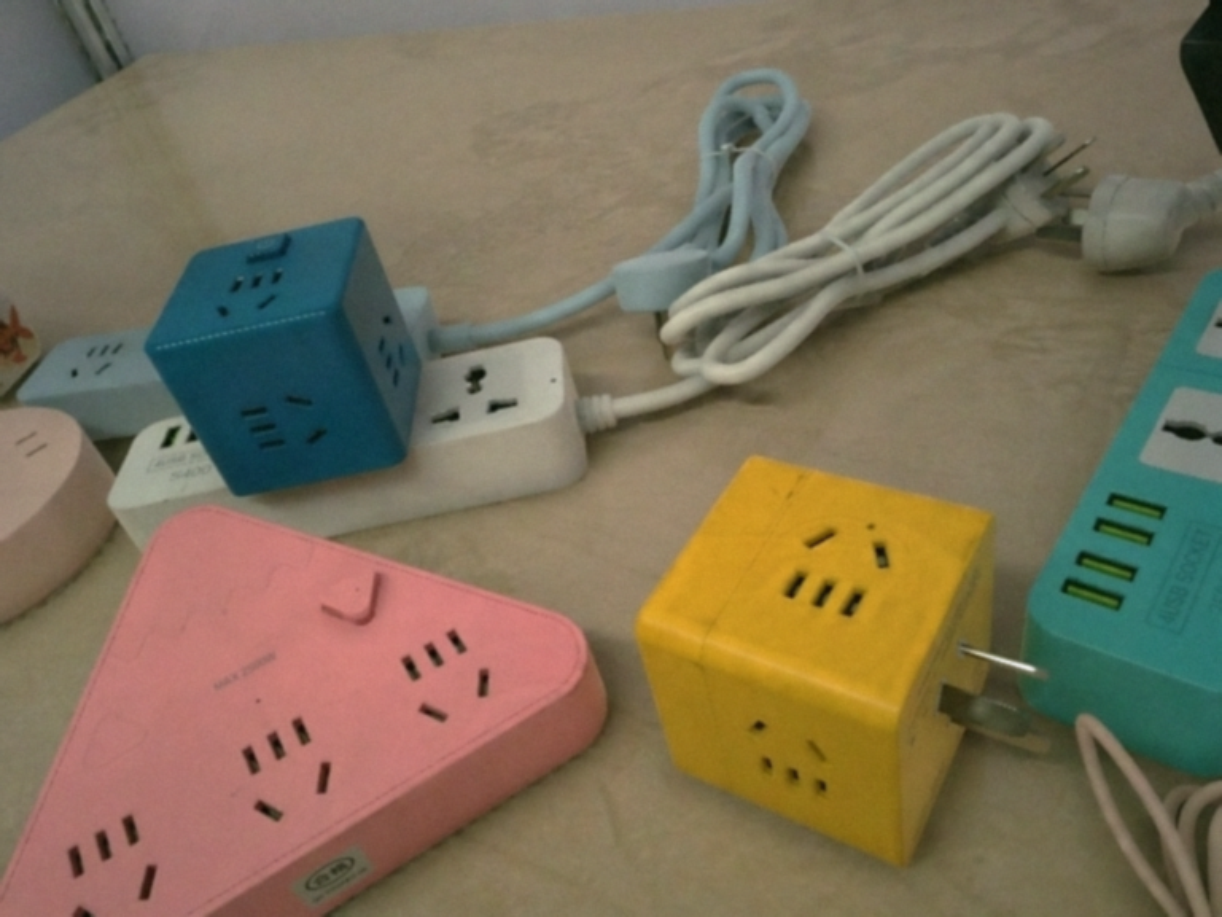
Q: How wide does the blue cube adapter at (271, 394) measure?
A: 81mm
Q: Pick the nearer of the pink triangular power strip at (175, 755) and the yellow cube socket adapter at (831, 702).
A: the yellow cube socket adapter
